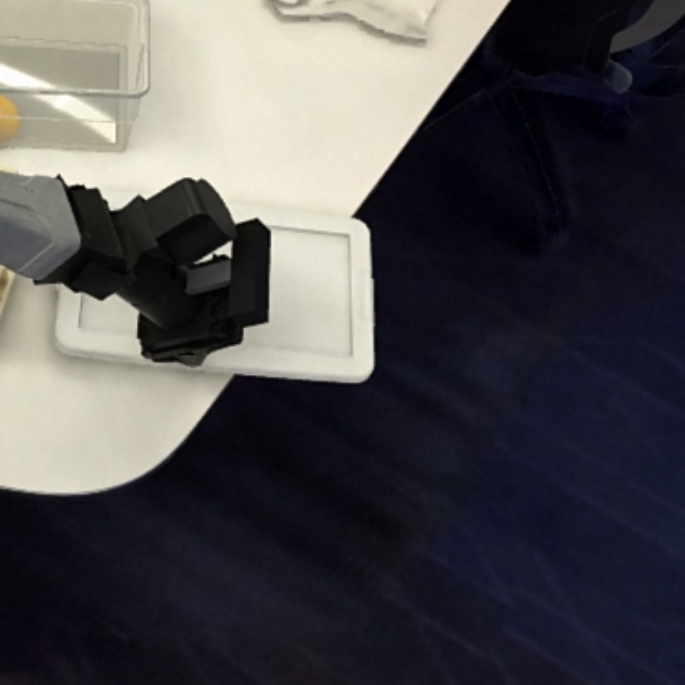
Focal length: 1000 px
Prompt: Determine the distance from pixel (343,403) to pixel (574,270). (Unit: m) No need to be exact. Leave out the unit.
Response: 0.6

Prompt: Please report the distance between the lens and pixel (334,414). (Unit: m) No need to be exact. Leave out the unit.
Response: 1.9

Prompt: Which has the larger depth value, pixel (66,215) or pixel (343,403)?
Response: pixel (343,403)

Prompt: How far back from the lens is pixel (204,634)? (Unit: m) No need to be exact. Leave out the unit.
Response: 1.6

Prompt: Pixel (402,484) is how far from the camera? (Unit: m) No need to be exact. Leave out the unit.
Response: 1.8

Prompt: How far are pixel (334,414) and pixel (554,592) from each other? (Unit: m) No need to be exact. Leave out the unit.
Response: 0.5

